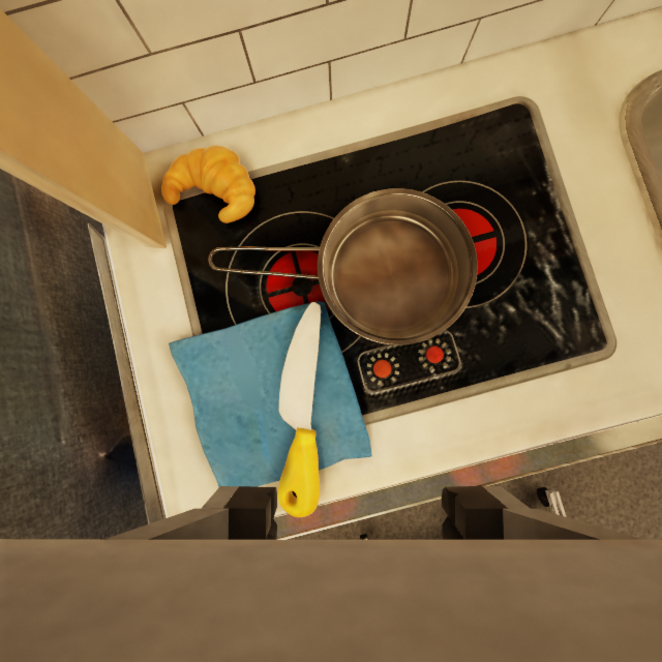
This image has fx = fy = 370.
How far into the scene is the golden orange croissant at <223, 183>, counting from the camera (cm)?
The golden orange croissant at <223, 183> lies at roughly 24.5 centimeters from the camera.
Work out how far the silver metal pot at <399, 287> is from the camera's viewpoint. [cm]
The depth of the silver metal pot at <399, 287> is 25.4 centimeters.
Could you estimate how far the toy knife at <308, 490> is from the camera (cm)?
The estimated depth of the toy knife at <308, 490> from the camera is 23.1 centimeters.
Tell me whether the surface at <603, 277> is closer to the camera than the surface at <126, 462>.
Yep.
